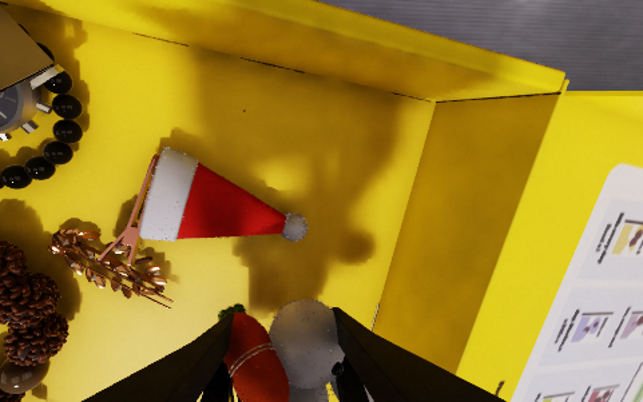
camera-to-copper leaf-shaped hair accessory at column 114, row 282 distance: 0.115 meters
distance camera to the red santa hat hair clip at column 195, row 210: 0.110 meters
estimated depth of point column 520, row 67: 0.088 meters
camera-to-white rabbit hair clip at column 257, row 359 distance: 0.099 meters
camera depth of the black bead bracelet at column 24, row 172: 0.096 meters
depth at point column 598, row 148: 0.108 meters
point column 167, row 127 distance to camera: 0.113 meters
